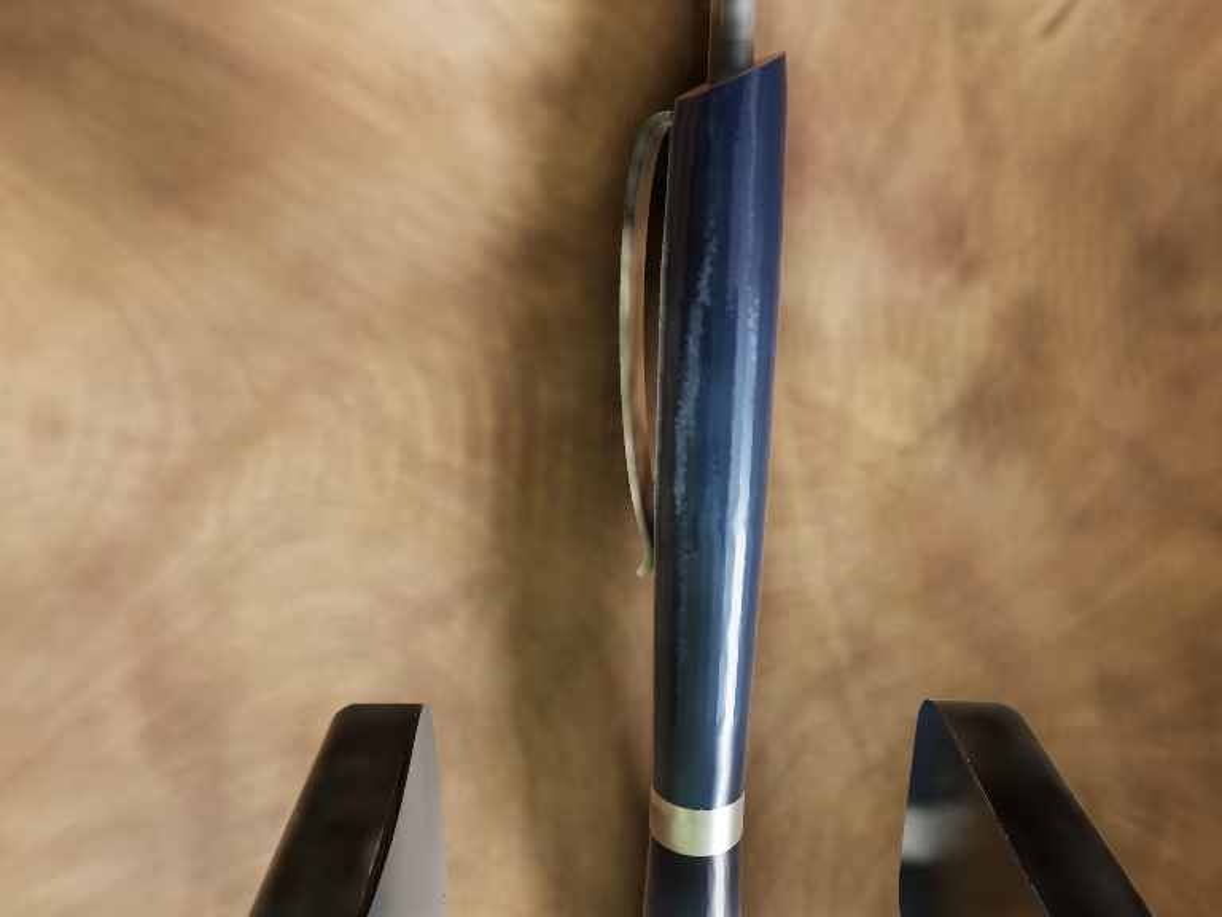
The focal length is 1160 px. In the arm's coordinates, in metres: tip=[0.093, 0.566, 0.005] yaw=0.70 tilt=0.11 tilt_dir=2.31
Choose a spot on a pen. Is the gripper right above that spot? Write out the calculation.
Pen: pixel (729, 464)
Going straight down, the gripper lands at: (660, 635)
Gap right in the picture ≈ 0.006 m
Gap up in the picture ≈ 0.020 m
Picture right, in the arm's axes = (cos(yaw), sin(yaw)) = (cos(0.70), sin(0.70)) = (0.765, 0.644)
Picture up, in the arm's axes = (-sin(yaw), cos(yaw)) = (-0.644, 0.765)
Move = gap right · picture right + gap up · picture up = 0.006 · (0.765, 0.644) + 0.020 · (-0.644, 0.765) = (-0.008, 0.019) m
Goal = tip + move = (0.093, 0.566) + (-0.008, 0.019) = (0.085, 0.585) m
Distance to move = √((-0.008)² + 0.019²) = 0.021 m
Lined up (within 0.02 m)? 0.021 ≥ 0.02, so no
